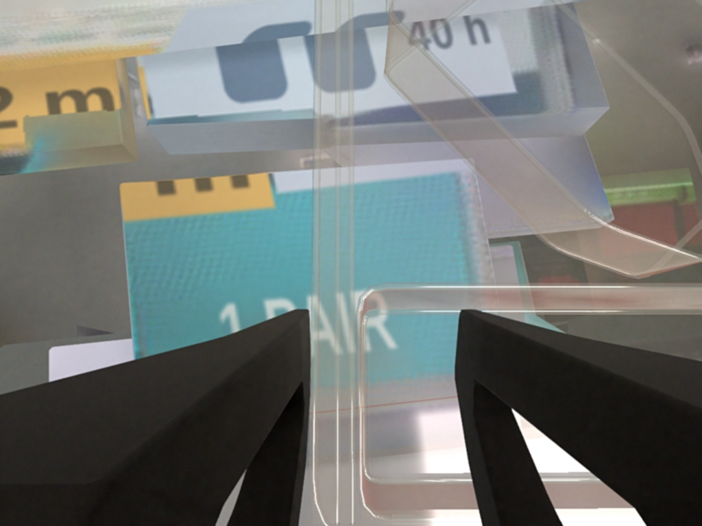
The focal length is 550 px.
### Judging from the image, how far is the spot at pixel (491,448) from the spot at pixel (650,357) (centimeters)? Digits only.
3.6

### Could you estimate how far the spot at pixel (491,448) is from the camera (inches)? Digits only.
3.2

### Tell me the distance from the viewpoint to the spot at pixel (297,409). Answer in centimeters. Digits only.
8.6

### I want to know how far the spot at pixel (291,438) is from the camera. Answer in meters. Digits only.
0.083

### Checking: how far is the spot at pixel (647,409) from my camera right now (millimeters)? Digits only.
40

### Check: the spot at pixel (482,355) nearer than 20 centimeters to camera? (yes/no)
Yes.

